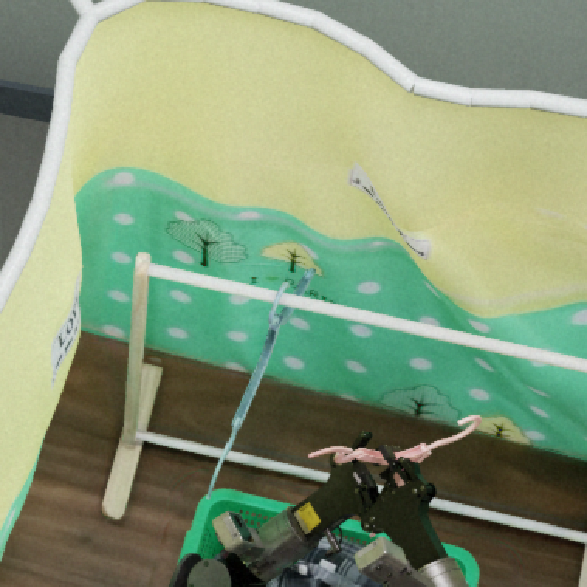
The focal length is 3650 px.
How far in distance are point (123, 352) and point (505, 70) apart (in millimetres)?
955

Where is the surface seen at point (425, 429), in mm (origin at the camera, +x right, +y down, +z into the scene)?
(166, 172, 4611)

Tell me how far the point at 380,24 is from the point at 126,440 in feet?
3.245

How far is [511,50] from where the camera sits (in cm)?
527.9

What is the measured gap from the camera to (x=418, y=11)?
17.184 ft

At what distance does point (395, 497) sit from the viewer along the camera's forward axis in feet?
13.272

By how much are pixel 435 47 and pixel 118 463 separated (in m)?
1.045

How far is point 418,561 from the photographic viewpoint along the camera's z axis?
402.1 centimetres

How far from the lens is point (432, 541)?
13.192ft

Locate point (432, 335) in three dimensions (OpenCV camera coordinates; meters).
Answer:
(0.158, 0.048, 4.152)

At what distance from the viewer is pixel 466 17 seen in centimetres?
522.9

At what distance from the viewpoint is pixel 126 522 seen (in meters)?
4.522

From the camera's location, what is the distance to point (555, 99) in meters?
3.830
